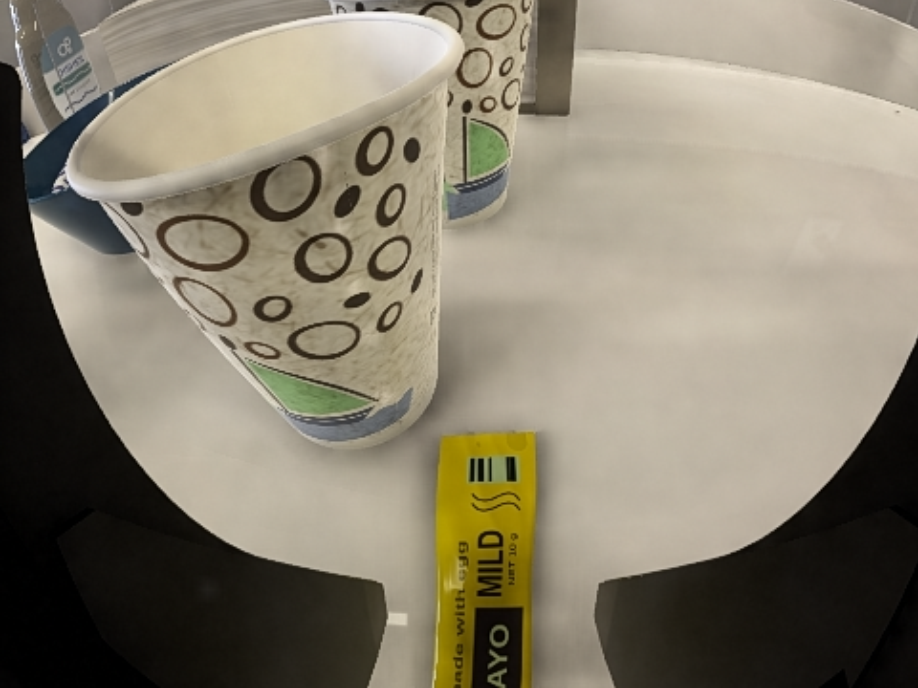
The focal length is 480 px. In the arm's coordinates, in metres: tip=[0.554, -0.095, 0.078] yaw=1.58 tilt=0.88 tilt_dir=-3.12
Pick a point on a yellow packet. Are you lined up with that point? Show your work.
Yellow packet: at (475, 620)
Going straight down, the gripper lands at: (491, 610)
Offset right in the picture ≈ -0.004 m
Offset up in the picture ≈ -0.003 m
Picture right, in the arm's axes = (cos(yaw), sin(yaw)) = (cos(1.58), sin(1.58)) = (-0.009, 1.000)
Picture up, in the arm's axes = (-sin(yaw), cos(yaw)) = (-1.000, -0.009)
Move = offset right * picture right + offset up * picture up = -0.004 * (-0.009, 1.000) + (-0.003) * (-1.000, -0.009) = (0.003, -0.004) m
Goal = tip + move = (0.554, -0.095) + (0.003, -0.004) = (0.557, -0.099) m
Length of the move = sqrt(0.003^2 + (-0.004)^2) = 0.005 m
Lined up (within 0.02 m)? 0.005 < 0.02, so yes
